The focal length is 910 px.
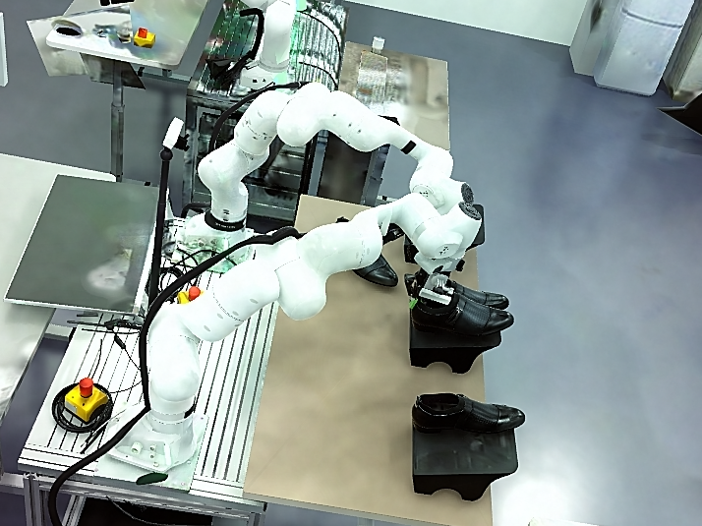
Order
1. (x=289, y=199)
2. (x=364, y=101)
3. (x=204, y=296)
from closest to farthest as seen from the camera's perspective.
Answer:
(x=204, y=296), (x=364, y=101), (x=289, y=199)

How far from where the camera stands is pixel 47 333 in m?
3.51

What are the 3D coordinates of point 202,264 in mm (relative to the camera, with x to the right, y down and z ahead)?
(-338, 4, 2068)

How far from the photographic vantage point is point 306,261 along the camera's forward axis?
2.03 meters

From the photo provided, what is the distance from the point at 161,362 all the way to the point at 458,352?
85.0 centimetres

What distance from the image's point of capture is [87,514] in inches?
108.30

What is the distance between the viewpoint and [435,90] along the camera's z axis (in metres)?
3.93

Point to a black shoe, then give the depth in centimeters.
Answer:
(468, 320), 244.1 centimeters

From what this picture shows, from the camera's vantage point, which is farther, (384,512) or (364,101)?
(364,101)

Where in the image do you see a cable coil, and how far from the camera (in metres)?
(105, 417), 2.346 metres

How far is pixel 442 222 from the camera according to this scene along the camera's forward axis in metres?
2.21

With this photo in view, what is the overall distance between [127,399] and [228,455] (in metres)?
0.32

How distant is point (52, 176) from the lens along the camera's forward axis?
122.90 inches

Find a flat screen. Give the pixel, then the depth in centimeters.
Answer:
[73,244], 276.7 centimeters

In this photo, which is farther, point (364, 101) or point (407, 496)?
point (364, 101)

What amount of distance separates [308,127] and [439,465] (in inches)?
37.41

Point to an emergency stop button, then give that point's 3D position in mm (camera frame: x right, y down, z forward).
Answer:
(85, 404), at (-675, 359, 2316)

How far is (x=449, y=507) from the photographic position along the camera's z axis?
2179mm

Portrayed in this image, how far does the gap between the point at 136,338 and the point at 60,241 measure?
422 millimetres

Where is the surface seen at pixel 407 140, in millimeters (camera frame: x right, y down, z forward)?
(159, -345, 2551)

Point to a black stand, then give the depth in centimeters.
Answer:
(449, 465), 216.9 centimeters

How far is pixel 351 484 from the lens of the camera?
7.157 ft
